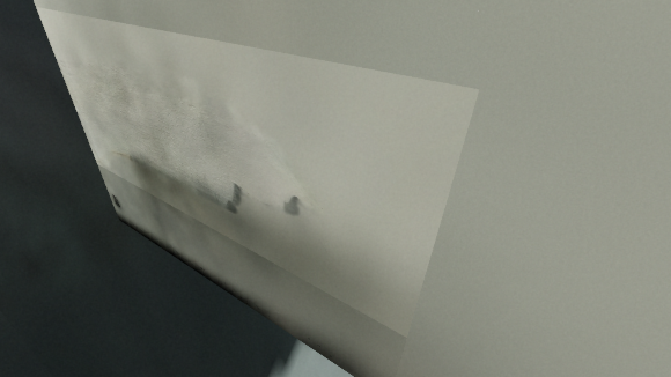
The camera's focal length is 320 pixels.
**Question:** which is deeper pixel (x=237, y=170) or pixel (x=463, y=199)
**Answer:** Pixel (x=237, y=170).

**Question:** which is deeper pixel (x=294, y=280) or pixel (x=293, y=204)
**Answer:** Pixel (x=294, y=280).

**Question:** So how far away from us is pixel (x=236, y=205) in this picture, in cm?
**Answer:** 146 cm.

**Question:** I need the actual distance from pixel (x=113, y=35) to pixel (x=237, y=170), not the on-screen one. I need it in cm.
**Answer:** 83 cm.

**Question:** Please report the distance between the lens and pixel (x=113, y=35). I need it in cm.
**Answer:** 139 cm.

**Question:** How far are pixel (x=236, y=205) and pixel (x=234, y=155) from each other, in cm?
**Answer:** 27 cm.

